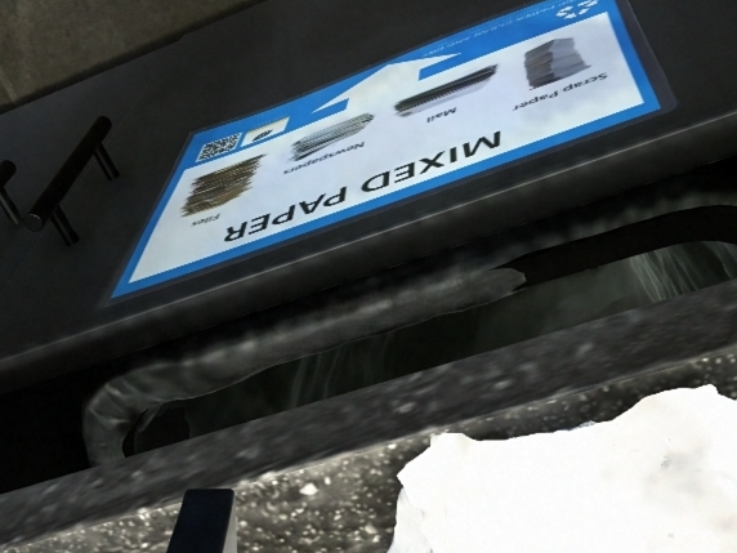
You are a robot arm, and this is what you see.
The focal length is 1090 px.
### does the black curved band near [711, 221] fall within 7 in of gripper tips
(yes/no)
no

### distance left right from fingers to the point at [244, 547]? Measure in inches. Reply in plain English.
Should be 2 in left.

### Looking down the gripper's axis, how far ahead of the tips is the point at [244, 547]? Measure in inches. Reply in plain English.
The point at [244, 547] is 6 in ahead.

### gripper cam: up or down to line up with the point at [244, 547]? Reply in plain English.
Shift down, then it points at the point at [244, 547].

